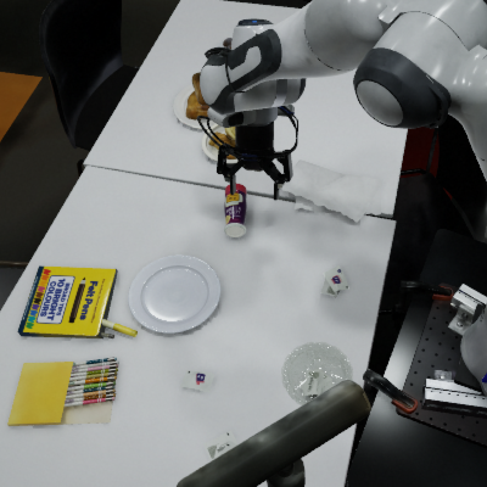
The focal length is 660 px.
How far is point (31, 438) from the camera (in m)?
1.191
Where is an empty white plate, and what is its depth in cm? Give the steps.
Location: (155, 297)
Edge pixels: (127, 294), (220, 294)
Size in the image = 220 - 127 = 93 px
Real size: about 19.0 cm
Depth = focal length * real size / size in the image = 660 * 19.0 / 93 = 134.8 cm
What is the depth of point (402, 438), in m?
1.168
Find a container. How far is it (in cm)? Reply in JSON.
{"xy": [236, 219], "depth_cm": 143.1}
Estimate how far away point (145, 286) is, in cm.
138.1
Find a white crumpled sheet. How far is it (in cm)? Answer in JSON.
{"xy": [317, 192], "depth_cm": 151.6}
